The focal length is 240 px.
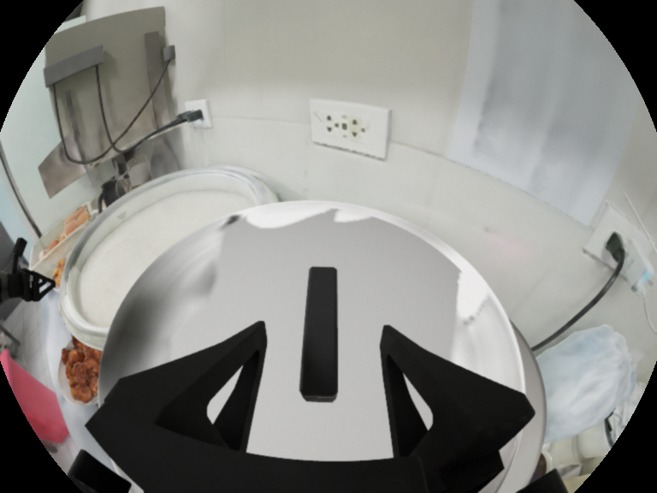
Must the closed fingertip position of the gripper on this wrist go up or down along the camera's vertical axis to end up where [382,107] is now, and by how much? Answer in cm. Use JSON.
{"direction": "up", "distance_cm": 21.7}

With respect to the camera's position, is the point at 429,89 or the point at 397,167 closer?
the point at 429,89

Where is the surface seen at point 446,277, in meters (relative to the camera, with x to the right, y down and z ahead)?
(0.109, 0.029, 0.203)

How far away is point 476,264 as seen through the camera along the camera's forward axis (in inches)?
12.26

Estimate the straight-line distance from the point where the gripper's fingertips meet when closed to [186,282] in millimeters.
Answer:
150

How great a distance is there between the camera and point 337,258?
8.40 inches

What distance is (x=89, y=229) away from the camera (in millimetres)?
329

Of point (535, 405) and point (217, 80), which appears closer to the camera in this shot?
point (535, 405)

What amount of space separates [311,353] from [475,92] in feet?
0.956

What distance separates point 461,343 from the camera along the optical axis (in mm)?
153

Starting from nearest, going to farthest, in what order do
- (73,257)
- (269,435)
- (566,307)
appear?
(269,435)
(566,307)
(73,257)

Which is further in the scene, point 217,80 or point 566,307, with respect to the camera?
point 217,80

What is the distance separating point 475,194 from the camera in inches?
10.24

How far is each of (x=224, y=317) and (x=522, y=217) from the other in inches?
13.60

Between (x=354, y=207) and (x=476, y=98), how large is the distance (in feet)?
0.650

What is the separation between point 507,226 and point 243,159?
1.625 ft

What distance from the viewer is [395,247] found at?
0.752 ft

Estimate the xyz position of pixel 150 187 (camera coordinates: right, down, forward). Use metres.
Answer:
(-0.430, -0.143, 0.454)

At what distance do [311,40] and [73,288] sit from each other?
0.552 meters

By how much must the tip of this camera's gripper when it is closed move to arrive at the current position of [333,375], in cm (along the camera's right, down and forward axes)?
(0.5, 2.6, 0.4)

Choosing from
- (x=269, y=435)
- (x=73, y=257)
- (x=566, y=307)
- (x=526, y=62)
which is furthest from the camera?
(x=73, y=257)

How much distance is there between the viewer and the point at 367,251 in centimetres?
22.3

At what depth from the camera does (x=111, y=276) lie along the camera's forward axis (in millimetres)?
286

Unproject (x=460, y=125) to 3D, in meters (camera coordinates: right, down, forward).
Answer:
(0.152, -0.139, 0.222)

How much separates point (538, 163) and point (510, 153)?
3.8 centimetres

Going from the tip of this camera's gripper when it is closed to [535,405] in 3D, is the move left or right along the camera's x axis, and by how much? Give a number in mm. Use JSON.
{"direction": "right", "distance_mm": 208}

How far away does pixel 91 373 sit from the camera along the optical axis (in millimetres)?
276
